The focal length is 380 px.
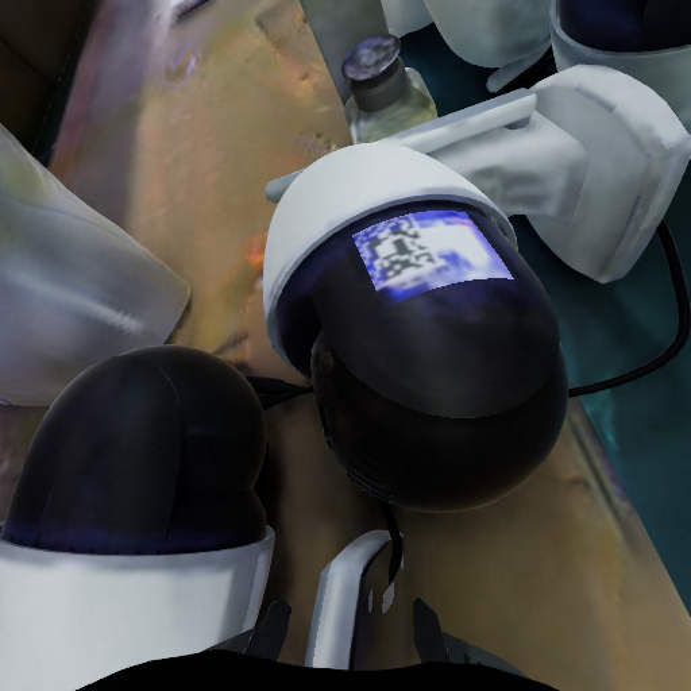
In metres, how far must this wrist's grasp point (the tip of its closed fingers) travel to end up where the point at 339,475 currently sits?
0.081

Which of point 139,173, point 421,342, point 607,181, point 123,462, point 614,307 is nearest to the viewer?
point 421,342

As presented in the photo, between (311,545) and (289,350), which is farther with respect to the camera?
(311,545)

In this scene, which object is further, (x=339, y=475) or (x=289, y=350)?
(x=339, y=475)

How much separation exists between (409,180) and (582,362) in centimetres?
12.8

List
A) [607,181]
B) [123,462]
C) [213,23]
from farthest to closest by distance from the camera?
[213,23] → [607,181] → [123,462]

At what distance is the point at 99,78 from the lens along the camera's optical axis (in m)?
0.590

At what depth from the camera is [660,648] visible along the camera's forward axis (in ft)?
0.441

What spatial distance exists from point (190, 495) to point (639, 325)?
0.212 meters

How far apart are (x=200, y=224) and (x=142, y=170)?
0.495 feet

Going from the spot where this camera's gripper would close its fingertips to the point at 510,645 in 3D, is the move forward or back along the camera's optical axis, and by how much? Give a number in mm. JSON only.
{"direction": "forward", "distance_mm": 27}

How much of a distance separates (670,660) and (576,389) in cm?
9.6

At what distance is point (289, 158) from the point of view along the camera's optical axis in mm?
327

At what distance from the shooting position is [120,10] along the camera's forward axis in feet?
2.264

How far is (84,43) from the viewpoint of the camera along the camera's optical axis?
2.280ft

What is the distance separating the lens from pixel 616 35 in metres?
0.154

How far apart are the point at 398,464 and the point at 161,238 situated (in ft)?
1.108

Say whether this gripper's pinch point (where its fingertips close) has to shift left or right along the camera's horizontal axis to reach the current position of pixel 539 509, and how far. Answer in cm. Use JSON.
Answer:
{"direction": "right", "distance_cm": 8.4}

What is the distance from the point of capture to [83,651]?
111 millimetres

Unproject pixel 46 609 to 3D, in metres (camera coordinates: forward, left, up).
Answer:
(0.112, 0.088, -0.078)

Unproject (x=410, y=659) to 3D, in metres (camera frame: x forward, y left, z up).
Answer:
(0.160, -0.028, -0.132)

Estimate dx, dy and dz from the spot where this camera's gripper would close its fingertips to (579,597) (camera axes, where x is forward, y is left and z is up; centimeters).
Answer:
(2.4, -9.2, -1.2)

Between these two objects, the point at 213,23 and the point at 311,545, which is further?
the point at 213,23

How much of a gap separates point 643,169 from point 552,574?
0.157 m

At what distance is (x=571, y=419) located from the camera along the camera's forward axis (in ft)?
0.564

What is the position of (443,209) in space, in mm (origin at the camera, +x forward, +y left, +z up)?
(123, -32, 44)

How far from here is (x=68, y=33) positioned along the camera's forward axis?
737 mm
